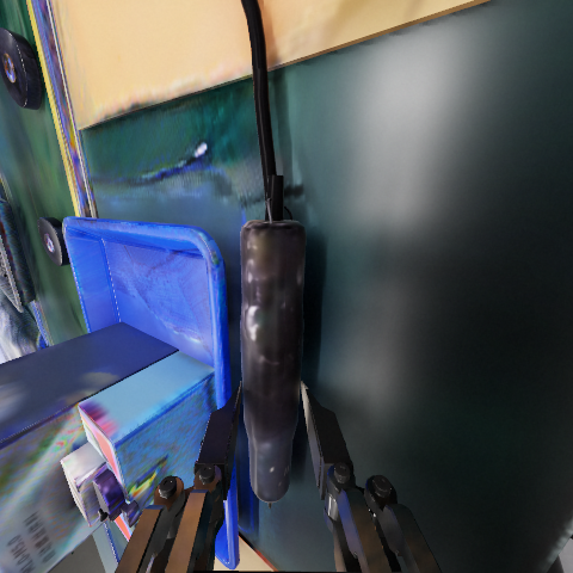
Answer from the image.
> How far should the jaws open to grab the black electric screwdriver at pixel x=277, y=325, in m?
The black electric screwdriver at pixel x=277, y=325: about 0.035 meters.
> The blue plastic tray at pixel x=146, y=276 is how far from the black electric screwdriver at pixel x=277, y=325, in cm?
It's about 18.5 centimeters.
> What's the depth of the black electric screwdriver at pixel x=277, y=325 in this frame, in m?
That's 0.123 meters.
